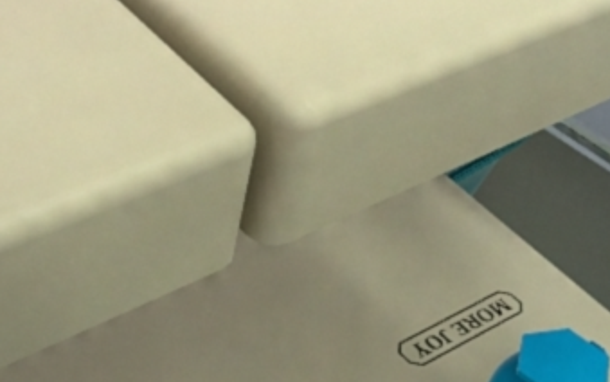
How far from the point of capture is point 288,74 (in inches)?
6.46

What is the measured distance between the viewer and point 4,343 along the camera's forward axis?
0.498 ft

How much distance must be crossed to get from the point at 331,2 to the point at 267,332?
0.835ft

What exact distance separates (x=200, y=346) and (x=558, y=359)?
10.0cm

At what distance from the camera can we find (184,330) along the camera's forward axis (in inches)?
16.50

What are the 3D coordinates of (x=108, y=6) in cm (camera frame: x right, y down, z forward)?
(-2.0, -1.9, 17.0)

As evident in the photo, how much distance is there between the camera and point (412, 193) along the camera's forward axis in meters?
0.48

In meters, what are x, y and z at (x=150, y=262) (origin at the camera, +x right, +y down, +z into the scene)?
(-0.015, 0.007, 0.160)

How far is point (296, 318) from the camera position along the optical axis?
1.408 feet

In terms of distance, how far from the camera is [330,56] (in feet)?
0.55

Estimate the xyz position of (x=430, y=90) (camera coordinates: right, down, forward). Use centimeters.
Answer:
(1.3, -1.1, 17.3)

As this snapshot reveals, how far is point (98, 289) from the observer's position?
0.16m

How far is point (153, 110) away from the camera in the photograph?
15.8cm

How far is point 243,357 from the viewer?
0.41 meters
